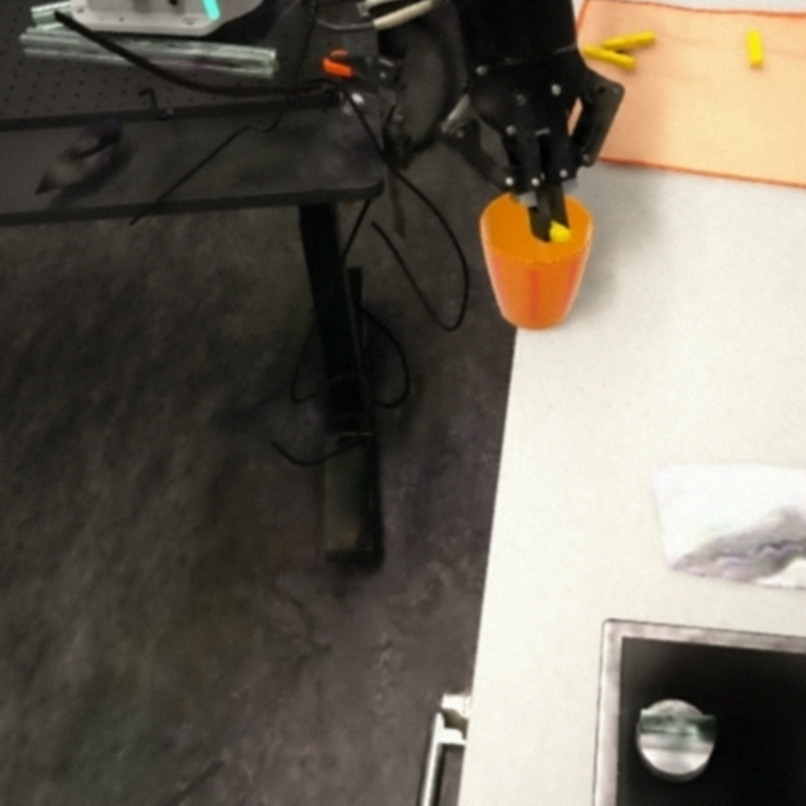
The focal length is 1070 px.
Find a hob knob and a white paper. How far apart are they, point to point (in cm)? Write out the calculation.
Hob knob: pixel (662, 742), depth ≈ 54.3 cm
White paper: pixel (797, 550), depth ≈ 64.6 cm
Gap across the image ≈ 12.1 cm
Depth gap = 64.6 - 54.3 = 10.3 cm
Distance = √(gap across the image² + depth gap²) = √(12.1² + 10.3²) = 15.9 cm
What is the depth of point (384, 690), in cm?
150.0
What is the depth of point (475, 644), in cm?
155.1
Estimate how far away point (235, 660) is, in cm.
152.7
